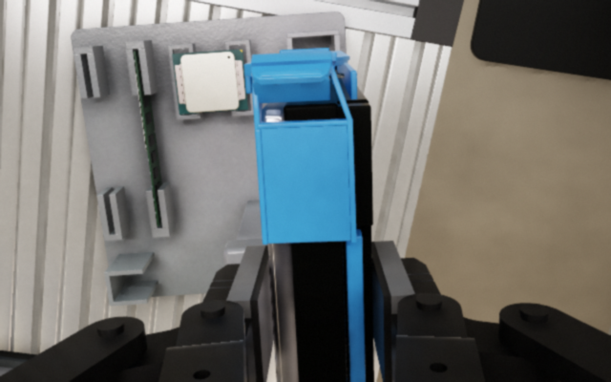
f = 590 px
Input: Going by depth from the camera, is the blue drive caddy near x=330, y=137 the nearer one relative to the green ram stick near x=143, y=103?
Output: yes
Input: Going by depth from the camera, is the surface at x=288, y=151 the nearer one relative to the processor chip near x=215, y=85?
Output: yes
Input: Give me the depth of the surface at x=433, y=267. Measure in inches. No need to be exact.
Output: approximately 55in
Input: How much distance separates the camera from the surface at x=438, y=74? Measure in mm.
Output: approximately 464mm
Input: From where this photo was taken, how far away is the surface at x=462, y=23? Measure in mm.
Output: approximately 1246mm
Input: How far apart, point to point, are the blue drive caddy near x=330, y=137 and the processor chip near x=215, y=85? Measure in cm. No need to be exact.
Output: approximately 33cm
